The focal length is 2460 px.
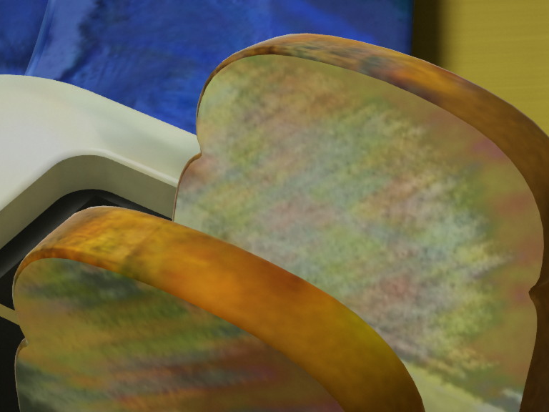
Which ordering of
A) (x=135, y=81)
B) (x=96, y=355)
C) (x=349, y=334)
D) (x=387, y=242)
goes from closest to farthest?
1. (x=349, y=334)
2. (x=96, y=355)
3. (x=387, y=242)
4. (x=135, y=81)

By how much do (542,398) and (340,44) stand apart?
0.267ft

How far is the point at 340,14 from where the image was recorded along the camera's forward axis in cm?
79.9

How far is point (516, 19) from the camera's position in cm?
85.6

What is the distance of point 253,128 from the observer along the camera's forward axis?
0.501 meters

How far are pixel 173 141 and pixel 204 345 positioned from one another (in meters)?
0.118

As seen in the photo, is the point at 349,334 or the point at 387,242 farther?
the point at 387,242

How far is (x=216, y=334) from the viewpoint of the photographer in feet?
1.416

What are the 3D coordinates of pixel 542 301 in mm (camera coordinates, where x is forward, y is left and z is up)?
(476, -52, -18)

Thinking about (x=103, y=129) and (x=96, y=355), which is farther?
(x=103, y=129)

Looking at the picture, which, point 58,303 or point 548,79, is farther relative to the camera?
point 548,79

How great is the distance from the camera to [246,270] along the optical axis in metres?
0.435

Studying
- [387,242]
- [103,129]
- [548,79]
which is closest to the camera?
[387,242]

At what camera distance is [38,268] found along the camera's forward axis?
45.2 cm

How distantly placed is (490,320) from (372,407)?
0.064 metres

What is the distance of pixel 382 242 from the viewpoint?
1.611 ft

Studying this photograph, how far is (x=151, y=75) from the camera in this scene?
2.529 feet

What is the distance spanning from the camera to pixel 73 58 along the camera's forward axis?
78.5 centimetres

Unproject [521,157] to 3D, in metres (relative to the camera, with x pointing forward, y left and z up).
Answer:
(0.470, -0.047, 0.009)

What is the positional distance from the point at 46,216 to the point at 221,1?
270 millimetres

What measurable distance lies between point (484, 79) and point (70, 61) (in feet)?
0.470

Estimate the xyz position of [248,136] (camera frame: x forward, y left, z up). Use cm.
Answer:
(50.2, 0.5, 1.4)
